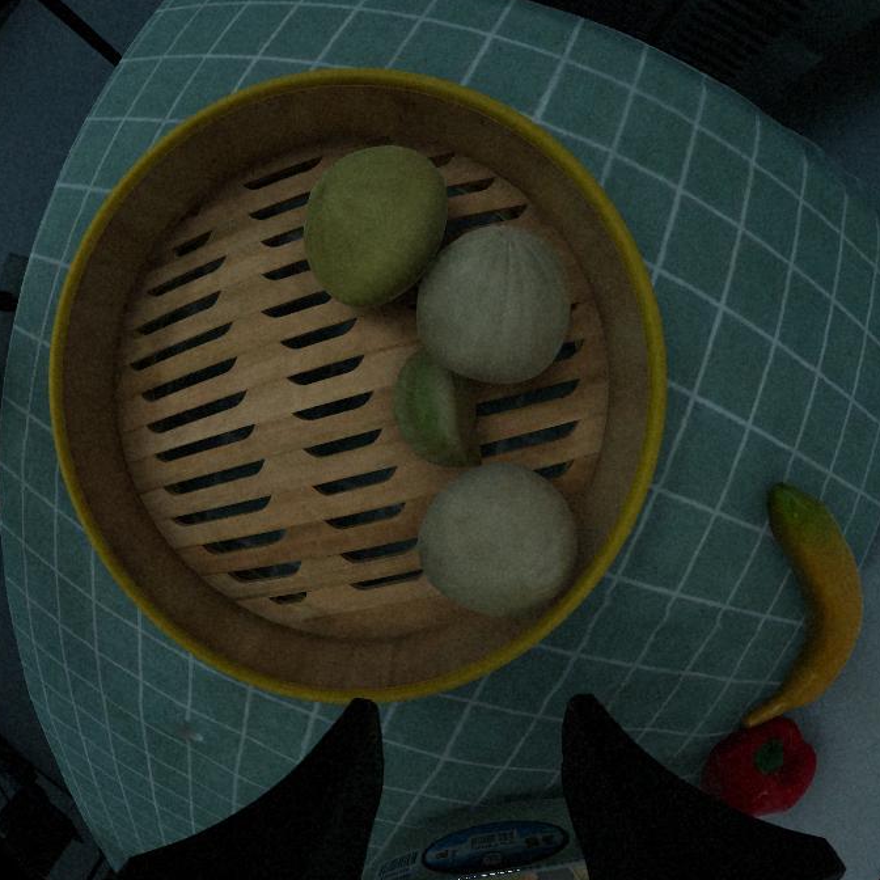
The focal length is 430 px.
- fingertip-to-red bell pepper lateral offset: right: 0.18 m
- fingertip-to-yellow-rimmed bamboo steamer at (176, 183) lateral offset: left: 0.11 m
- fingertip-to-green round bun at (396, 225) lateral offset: left: 0.02 m
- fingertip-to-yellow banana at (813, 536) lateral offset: right: 0.17 m
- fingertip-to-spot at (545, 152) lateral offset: right: 0.02 m
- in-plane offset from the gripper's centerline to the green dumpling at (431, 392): left: 0.01 m, then up: 0.08 m
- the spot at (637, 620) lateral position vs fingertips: right: 0.08 m
